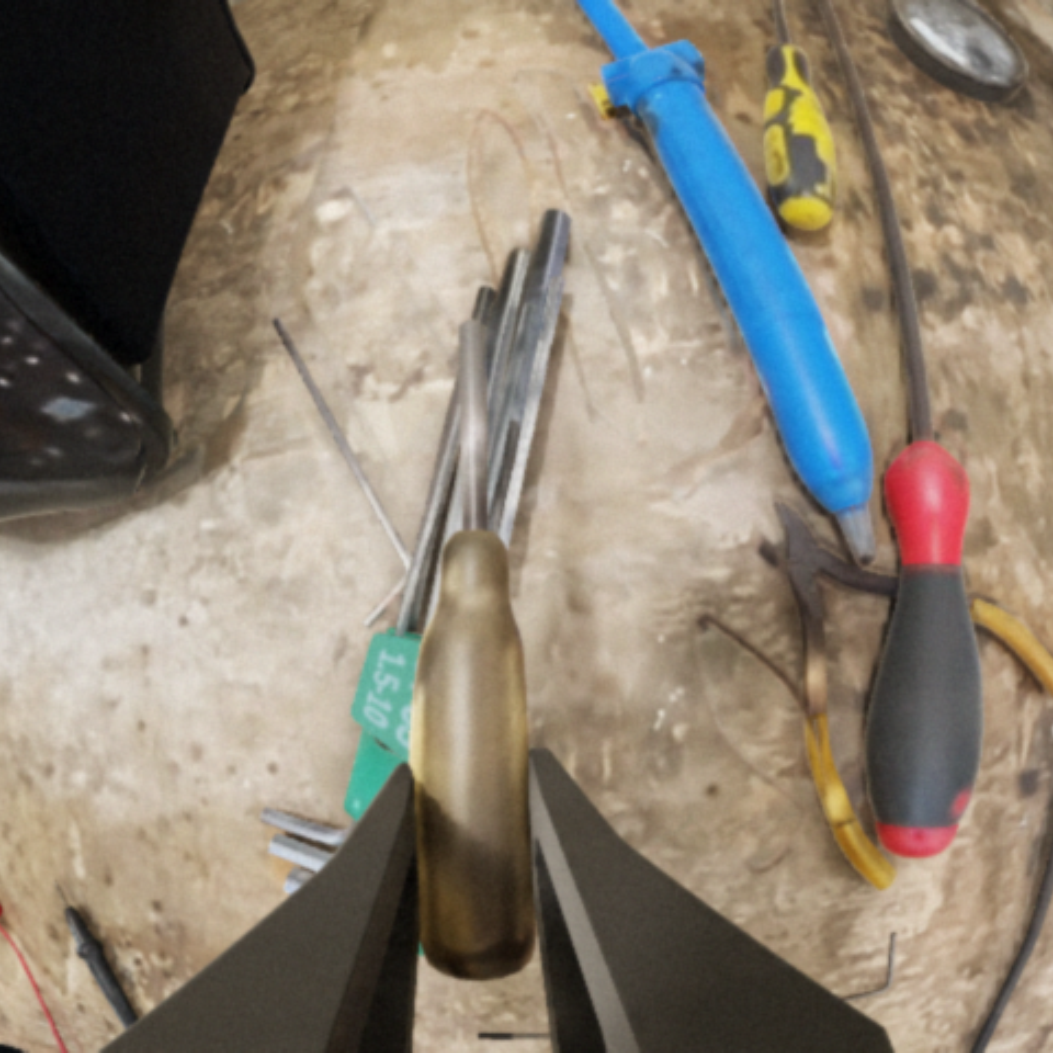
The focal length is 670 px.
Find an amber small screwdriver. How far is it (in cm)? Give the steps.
Position in the image: (481, 799)
Edge pixels: (419, 652), (524, 647)
Apparent size = sqrt((524 - 419)^2 + (652 - 647)^2) = 105 px
Actual size: about 1.6 cm
Depth = focal length * actual size / apparent size = 670 * 1.6 / 105 = 10.2 cm
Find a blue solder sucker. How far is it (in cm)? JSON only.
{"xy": [667, 115], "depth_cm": 19.2}
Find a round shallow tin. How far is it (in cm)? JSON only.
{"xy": [972, 53], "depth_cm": 19.2}
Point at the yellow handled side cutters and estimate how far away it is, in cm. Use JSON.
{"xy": [814, 648], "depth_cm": 17.2}
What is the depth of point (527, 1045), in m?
0.17
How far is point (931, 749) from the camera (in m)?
0.14
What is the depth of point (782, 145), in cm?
18.3
